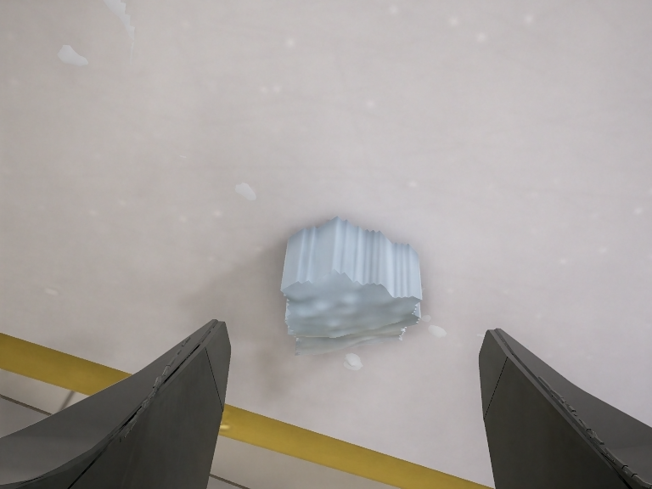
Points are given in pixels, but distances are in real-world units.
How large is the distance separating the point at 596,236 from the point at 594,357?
0.04 metres

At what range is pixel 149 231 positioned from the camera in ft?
0.53

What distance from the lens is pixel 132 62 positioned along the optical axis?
0.449ft

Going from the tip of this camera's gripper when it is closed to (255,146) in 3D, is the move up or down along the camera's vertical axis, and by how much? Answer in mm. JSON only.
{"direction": "up", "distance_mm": 35}

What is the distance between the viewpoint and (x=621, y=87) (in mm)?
135

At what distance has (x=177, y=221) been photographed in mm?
160

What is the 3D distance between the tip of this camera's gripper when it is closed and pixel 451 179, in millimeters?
36

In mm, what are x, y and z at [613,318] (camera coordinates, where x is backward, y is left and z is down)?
(-172, -71, 18)

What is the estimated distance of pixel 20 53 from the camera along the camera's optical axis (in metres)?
0.14

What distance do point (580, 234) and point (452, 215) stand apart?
29mm

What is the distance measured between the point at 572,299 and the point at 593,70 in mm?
59

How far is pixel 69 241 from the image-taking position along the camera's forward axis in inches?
6.51

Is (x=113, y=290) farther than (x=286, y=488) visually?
No

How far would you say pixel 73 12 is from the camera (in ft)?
0.43

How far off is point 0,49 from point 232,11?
0.05m

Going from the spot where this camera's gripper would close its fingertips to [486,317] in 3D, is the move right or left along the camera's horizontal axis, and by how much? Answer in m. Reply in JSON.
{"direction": "right", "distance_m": 0.034}

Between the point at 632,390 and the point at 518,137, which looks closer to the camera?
the point at 518,137

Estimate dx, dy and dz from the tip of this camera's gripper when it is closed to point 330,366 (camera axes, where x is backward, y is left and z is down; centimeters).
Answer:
(-4.5, 0.4, 1.8)

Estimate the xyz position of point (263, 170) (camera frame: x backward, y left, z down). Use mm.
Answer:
(-151, 13, -16)

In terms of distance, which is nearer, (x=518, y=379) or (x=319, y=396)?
(x=518, y=379)

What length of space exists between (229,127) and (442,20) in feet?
0.15

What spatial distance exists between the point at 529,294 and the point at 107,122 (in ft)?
0.34

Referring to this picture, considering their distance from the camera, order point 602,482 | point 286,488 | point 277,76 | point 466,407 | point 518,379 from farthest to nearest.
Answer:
1. point 286,488
2. point 466,407
3. point 277,76
4. point 518,379
5. point 602,482

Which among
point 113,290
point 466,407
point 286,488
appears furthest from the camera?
point 286,488

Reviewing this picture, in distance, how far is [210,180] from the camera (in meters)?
0.15

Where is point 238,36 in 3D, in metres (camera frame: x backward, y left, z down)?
(-0.133, 0.017, -0.039)

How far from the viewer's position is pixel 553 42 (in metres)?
0.13
